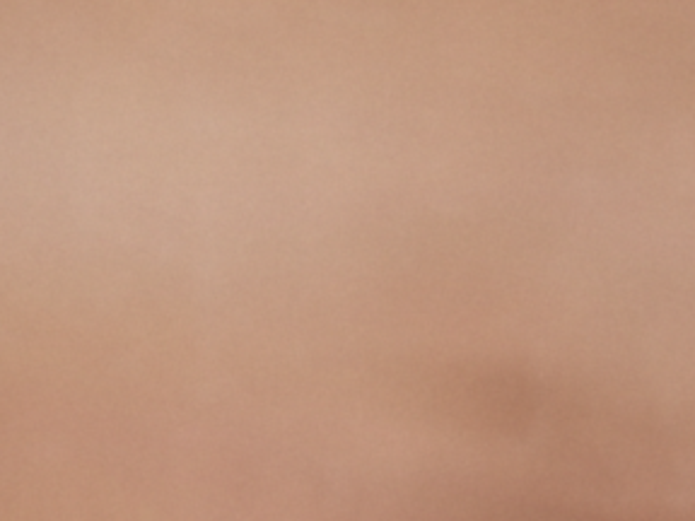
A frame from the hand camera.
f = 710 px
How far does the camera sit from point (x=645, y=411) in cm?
53.6 cm
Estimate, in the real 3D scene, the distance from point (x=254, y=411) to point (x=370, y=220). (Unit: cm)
16.5 cm
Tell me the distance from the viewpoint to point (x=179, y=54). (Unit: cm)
52.8 cm
